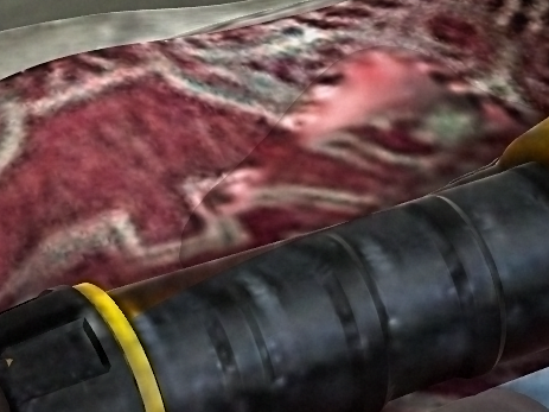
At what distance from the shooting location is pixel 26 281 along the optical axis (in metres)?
0.500

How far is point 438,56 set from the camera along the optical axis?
1.893 ft

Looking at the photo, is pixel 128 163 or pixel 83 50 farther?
pixel 83 50

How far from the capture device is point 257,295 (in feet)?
1.530

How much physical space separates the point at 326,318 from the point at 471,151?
0.096 m

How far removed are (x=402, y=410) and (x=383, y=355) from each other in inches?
0.67

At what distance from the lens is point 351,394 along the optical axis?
474 mm

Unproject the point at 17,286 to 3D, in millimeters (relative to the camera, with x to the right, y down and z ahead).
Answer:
(-57, 18, 499)

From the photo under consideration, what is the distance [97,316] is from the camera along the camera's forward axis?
0.451 meters

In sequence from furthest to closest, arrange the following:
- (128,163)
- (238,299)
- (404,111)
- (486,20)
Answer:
(486,20), (404,111), (128,163), (238,299)

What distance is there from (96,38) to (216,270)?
0.576ft

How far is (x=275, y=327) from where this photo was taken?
0.464 metres

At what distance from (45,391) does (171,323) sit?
31 mm

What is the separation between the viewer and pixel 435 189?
537mm

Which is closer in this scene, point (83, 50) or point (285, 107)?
point (285, 107)

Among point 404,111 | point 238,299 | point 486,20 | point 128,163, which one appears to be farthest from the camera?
point 486,20

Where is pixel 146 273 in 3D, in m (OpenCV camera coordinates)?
(-0.029, 0.015, 0.508)

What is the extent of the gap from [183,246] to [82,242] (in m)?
0.023

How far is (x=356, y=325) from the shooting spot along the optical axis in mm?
469

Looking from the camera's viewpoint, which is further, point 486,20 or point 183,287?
point 486,20

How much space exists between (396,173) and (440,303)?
0.065 m

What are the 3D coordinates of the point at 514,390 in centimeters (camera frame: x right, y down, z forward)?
(4.7, 3.6, 44.2)

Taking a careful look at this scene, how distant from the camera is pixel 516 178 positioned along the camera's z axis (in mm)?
503
